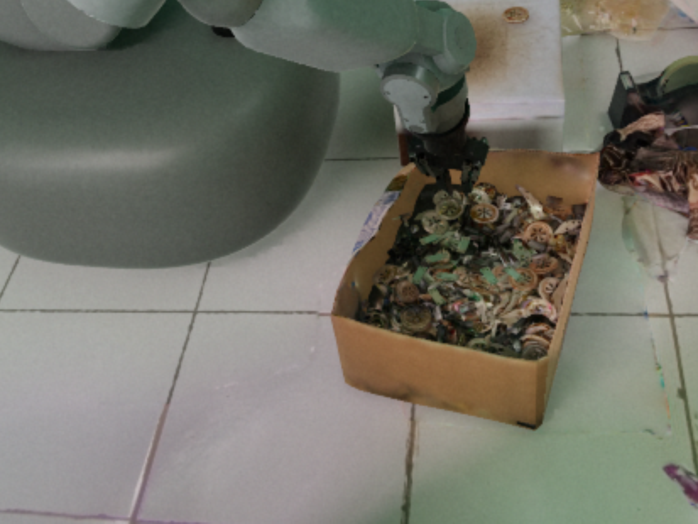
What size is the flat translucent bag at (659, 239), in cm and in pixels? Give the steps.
True size ≈ 7.9 cm
Edges: (622, 225), (681, 248)
Apparent size = √((681 − 622)² + (248 − 225)²) = 63 px
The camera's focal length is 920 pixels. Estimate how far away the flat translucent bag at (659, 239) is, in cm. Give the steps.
Distance = focal length × true size / apparent size = 920 × 7.9 / 63 = 115.4 cm
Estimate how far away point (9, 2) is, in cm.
123.4
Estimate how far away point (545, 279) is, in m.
1.13
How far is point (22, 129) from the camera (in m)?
1.17
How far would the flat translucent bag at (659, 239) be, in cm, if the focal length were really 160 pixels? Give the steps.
Distance = focal length × true size / apparent size = 160 × 7.9 / 63 = 20.1 cm
